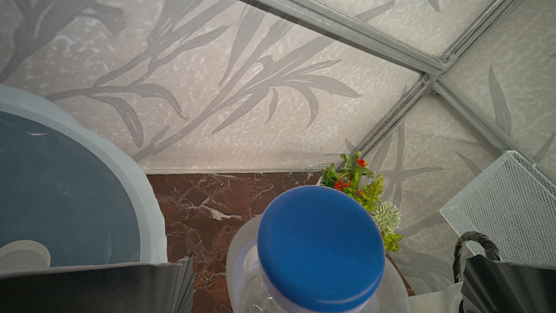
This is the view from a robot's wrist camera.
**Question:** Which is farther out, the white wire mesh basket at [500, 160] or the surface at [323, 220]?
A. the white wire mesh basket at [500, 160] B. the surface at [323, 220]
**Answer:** A.

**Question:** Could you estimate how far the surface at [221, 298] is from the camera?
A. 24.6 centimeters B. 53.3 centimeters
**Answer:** B.

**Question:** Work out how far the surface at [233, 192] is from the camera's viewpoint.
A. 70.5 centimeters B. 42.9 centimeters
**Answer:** A.

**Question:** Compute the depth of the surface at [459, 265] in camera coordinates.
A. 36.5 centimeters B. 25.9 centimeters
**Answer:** A.

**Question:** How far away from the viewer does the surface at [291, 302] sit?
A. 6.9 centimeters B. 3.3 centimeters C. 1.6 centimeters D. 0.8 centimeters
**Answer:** A.

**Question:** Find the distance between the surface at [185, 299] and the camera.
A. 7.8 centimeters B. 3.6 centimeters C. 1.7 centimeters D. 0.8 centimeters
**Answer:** A.

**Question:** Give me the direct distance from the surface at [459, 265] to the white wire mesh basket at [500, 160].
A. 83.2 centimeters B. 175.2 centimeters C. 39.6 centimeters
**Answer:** C.

